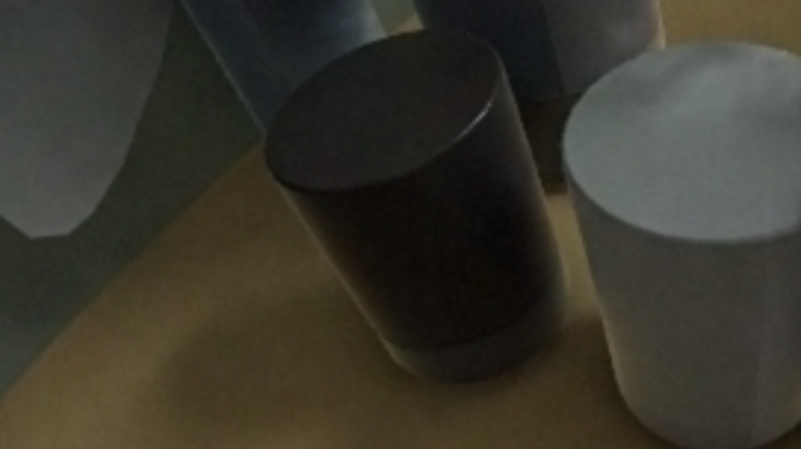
Tell me the width of the dark jar at (453, 155) in the real world. Answer in a sentence.
The physical width of the dark jar at (453, 155) comes out to 58 mm.

Please, the length of the dark jar at (453, 155)? Answer in a sentence.
Tip to tip, the dark jar at (453, 155) measures about 100 mm.

For this image, determine the depth of the light grey tub at (704, 205). Answer in a sentence.
The distance between the lens and the light grey tub at (704, 205) is 115 mm.

